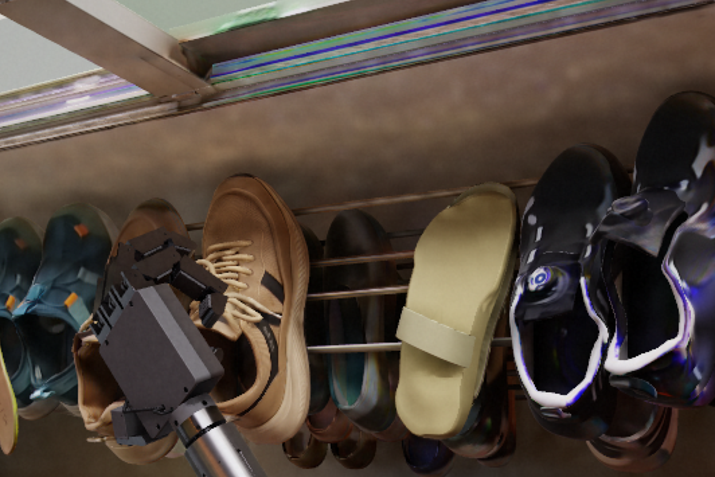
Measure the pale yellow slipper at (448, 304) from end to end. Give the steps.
Actual span: about 24.0 cm
Endpoints: (416, 435), (477, 192)
Span in pixels = sqrt((477 - 416)^2 + (435 - 192)^2) = 251 px
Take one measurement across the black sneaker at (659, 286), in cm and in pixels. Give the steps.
Actual span: about 26.8 cm
Endpoints: (642, 398), (690, 90)
Span in pixels = sqrt((690 - 642)^2 + (398 - 90)^2) = 312 px
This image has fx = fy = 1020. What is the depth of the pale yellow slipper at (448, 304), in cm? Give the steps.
Distance = focal length * actual span / span in pixels = 1020 * 24.0 / 251 = 97.5 cm
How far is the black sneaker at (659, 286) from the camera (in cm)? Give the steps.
Distance = focal length * actual span / span in pixels = 1020 * 26.8 / 312 = 87.6 cm
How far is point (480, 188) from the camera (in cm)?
100.0
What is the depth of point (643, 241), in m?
0.813
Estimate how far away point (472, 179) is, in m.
1.174
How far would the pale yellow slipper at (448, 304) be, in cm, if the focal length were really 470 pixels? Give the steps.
Distance = focal length * actual span / span in pixels = 470 * 24.0 / 251 = 44.9 cm
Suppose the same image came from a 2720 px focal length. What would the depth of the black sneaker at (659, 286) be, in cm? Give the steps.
Distance = focal length * actual span / span in pixels = 2720 * 26.8 / 312 = 233.6 cm
